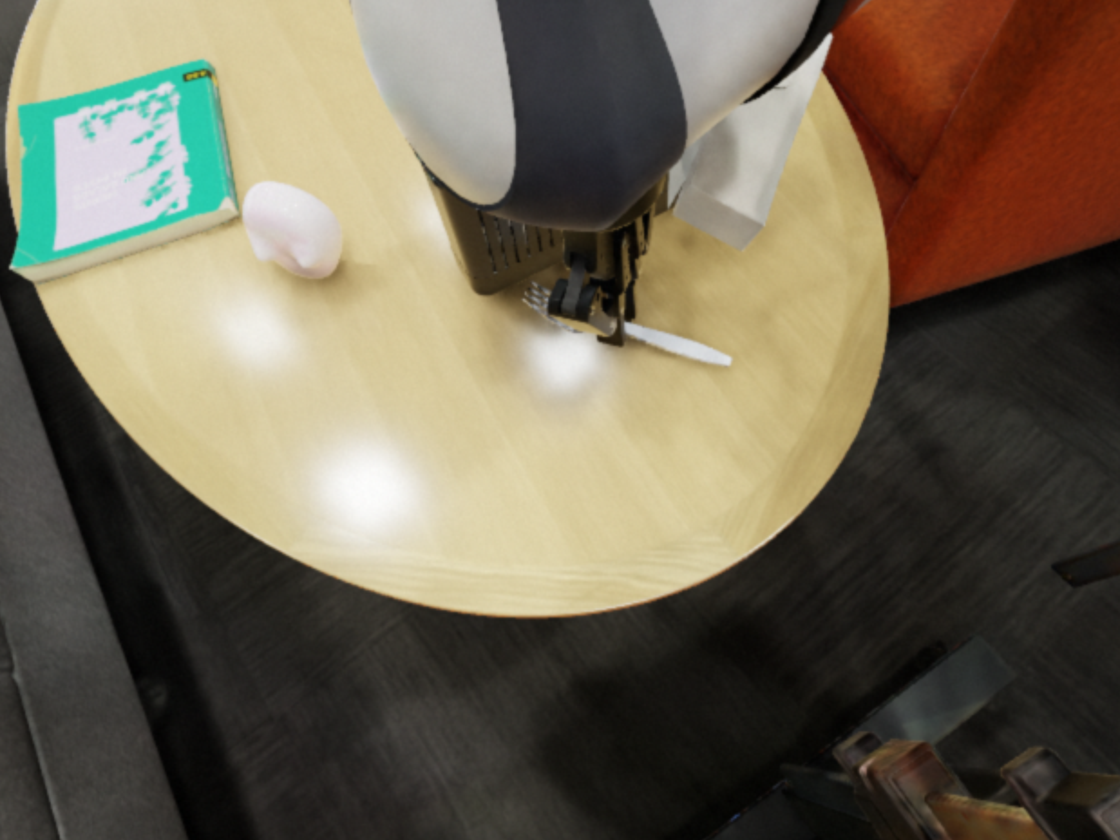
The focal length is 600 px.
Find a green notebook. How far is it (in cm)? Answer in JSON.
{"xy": [100, 171], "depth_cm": 56.6}
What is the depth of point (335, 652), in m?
0.927
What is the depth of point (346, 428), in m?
0.447
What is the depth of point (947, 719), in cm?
75.5
